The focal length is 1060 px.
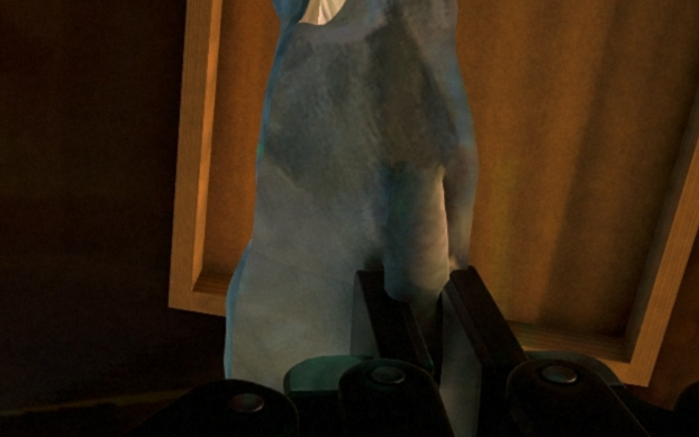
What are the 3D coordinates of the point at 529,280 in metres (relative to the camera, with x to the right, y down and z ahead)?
(0.063, 0.022, 0.379)

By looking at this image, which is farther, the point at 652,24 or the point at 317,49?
the point at 652,24

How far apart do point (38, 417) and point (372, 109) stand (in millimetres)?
319

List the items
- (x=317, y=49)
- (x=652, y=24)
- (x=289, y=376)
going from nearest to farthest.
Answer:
(x=289, y=376)
(x=317, y=49)
(x=652, y=24)

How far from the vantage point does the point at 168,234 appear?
0.394 metres

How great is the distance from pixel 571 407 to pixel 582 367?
1.1 centimetres

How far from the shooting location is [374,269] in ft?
0.555

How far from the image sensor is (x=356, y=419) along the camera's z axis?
0.119 meters

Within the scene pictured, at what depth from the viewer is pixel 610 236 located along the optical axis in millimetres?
370

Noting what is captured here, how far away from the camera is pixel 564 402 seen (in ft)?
0.403

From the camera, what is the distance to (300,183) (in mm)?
171

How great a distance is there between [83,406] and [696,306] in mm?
241

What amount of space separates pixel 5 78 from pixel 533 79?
0.183 m

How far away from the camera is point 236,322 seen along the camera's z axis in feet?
0.618

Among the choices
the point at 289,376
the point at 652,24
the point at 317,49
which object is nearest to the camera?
the point at 289,376

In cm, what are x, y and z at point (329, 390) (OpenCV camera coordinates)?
(-0.2, 2.2, 13.4)

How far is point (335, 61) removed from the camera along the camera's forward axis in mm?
165

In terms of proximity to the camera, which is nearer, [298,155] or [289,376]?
[289,376]

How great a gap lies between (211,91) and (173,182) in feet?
0.151

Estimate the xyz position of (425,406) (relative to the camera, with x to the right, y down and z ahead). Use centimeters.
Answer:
(0.9, 2.2, 12.2)

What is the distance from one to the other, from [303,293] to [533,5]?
0.191m

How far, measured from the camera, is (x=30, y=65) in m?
0.372

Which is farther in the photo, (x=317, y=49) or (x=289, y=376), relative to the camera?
(x=317, y=49)
